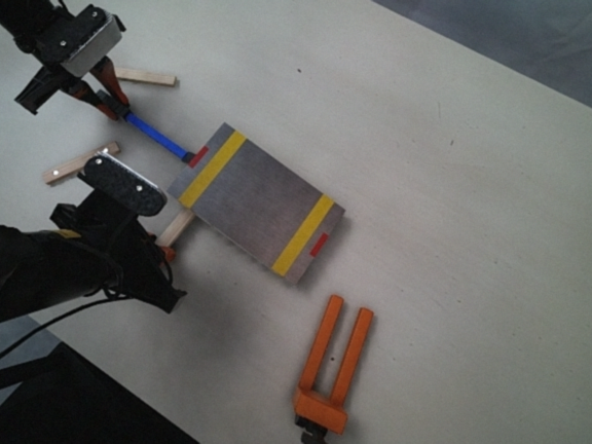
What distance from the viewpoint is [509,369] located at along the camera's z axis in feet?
1.283

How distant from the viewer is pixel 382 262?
0.406 metres

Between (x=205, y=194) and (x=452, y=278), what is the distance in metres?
0.346

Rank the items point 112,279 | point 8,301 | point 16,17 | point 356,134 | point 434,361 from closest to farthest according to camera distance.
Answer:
point 8,301
point 112,279
point 16,17
point 434,361
point 356,134

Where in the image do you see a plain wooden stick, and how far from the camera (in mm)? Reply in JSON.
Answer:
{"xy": [185, 220], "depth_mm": 371}

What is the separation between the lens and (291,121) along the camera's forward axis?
44.4 centimetres

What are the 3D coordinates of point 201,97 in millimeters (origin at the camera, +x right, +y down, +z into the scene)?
(-149, -194, 438)

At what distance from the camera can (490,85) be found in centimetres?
49.7

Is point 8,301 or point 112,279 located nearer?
point 8,301

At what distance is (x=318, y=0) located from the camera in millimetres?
506

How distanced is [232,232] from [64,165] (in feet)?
0.875

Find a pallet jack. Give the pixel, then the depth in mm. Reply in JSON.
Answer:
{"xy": [335, 418], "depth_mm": 318}

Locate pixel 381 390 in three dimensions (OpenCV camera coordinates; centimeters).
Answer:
(10.1, 20.5, 36.7)

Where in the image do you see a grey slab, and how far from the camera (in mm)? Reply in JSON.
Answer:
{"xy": [268, 219], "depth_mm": 368}

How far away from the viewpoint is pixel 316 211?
38.4cm

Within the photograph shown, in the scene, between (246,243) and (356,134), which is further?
(356,134)

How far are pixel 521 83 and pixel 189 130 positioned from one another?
532mm

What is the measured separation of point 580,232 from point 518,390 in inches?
9.31

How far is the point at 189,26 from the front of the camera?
46.7 cm

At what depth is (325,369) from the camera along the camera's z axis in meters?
0.365
